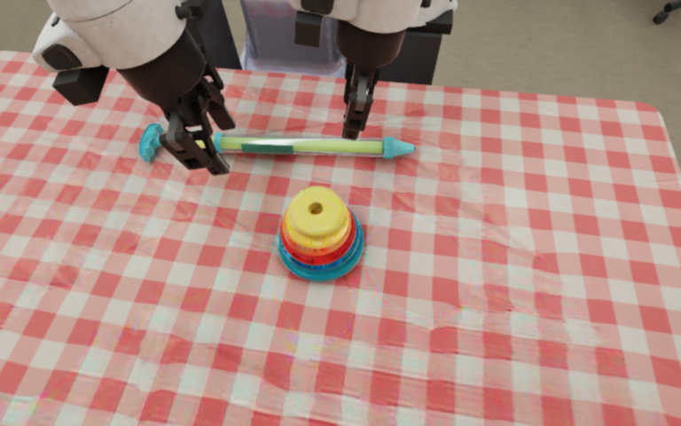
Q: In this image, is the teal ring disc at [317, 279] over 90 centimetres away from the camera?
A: no
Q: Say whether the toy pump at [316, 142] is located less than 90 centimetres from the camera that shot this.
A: yes
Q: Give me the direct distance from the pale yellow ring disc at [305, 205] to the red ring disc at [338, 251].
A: ~7 centimetres
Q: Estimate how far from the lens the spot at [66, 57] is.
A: ~33 centimetres
